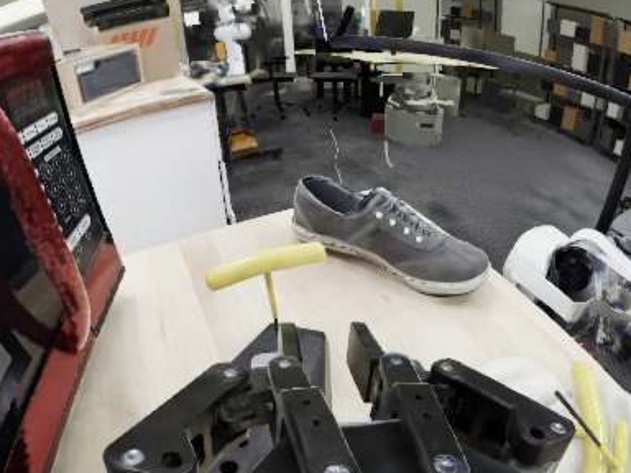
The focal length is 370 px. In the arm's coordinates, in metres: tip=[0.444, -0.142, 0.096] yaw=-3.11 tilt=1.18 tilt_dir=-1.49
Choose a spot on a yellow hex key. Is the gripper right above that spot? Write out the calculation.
Yellow hex key: pixel (230, 268)
Spot straight below the gripper: (316, 423)
Gap right in the image ≈ -0.047 m
Gap up in the image ≈ 0.065 m
Image right, in the arm's axes = (cos(yaw), sin(yaw)) = (cos(-3.11), sin(-3.11)) = (-1.000, -0.032)
Image up, in the arm's axes = (-sin(yaw), cos(yaw)) = (0.032, -1.000)
Move = gap right × image right + gap up × image up = -0.047 × (-1.000, -0.032) + 0.065 × (0.032, -1.000) = (0.049, -0.063) m
Goal = tip + move = (0.444, -0.142) + (0.049, -0.063) = (0.493, -0.205) m
Distance to move = √(0.049² + (-0.063)²) = 0.080 m
Lined up (within 0.02 m)? 0.080 ≥ 0.02, so no
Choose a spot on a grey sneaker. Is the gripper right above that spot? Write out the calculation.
Grey sneaker: pixel (378, 240)
Spot straight below the gripper: (316, 423)
Gap right in the image ≈ 0.084 m
Gap up in the image ≈ 0.186 m
Image right, in the arm's axes = (cos(yaw), sin(yaw)) = (cos(-3.11), sin(-3.11)) = (-1.000, -0.032)
Image up, in the arm's axes = (-sin(yaw), cos(yaw)) = (0.032, -1.000)
Move = gap right × image right + gap up × image up = 0.084 × (-1.000, -0.032) + 0.186 × (0.032, -1.000) = (-0.078, -0.189) m
Goal = tip + move = (0.444, -0.142) + (-0.078, -0.189) = (0.366, -0.331) m
Distance to move = √((-0.078)² + (-0.189)²) = 0.204 m
Lined up (within 0.02 m)? 0.204 ≥ 0.02, so no
